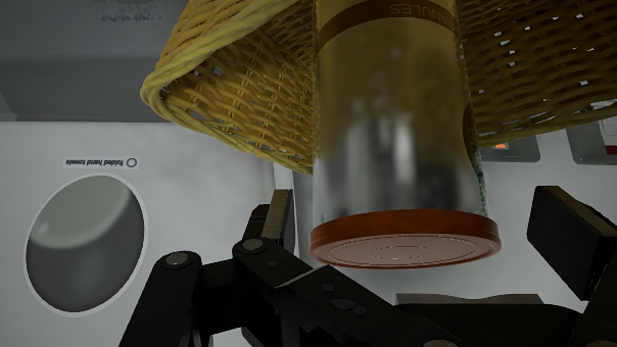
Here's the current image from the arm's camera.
For the point at (485,29) versus the point at (18,76), the deeper object is the point at (18,76).
For the point at (457,321) versus the point at (436,188), the deeper object is the point at (436,188).
As the crow flies, the point at (485,29) to the point at (582,29) is 0.05 m.
From the point at (539,89) to the point at (18,76) it is 0.33 m.
Seen from the camera, the point at (539,89) lies at a depth of 0.22 m.
The point at (610,113) lies at roughly 0.21 m from the camera.
The point at (582,29) lies at roughly 0.22 m from the camera.
The point at (436,188) and the point at (457,321) are 0.07 m apart.
